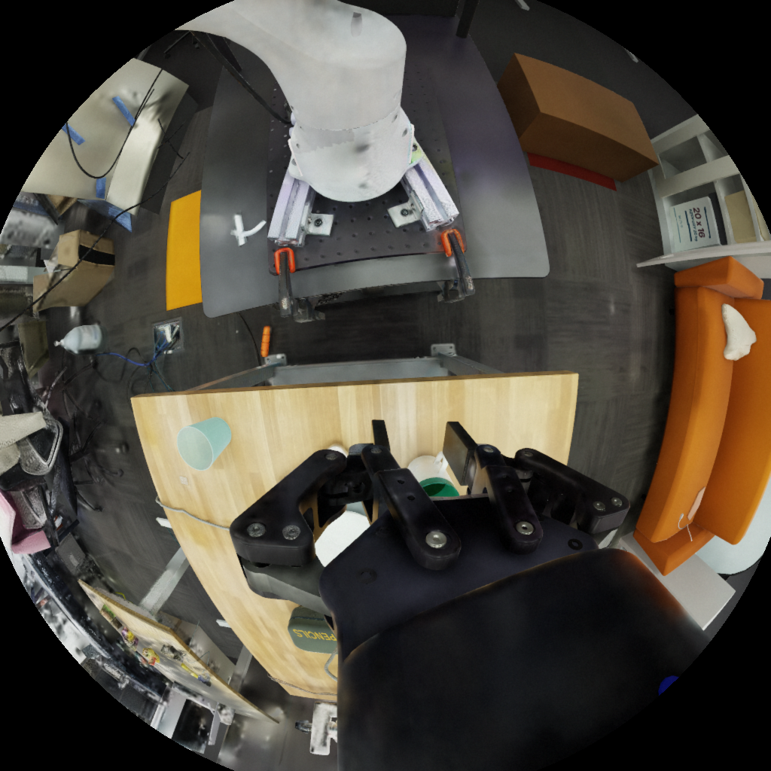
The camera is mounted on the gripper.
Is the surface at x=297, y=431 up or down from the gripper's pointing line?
It's down.
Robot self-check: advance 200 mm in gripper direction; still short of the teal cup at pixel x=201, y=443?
yes
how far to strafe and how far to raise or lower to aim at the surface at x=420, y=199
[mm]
That's 49 mm right and 231 mm up.
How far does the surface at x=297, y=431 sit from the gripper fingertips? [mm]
Around 337 mm to the surface at x=297, y=431.
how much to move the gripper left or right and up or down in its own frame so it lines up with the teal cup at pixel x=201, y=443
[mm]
It's 328 mm left and 142 mm down.
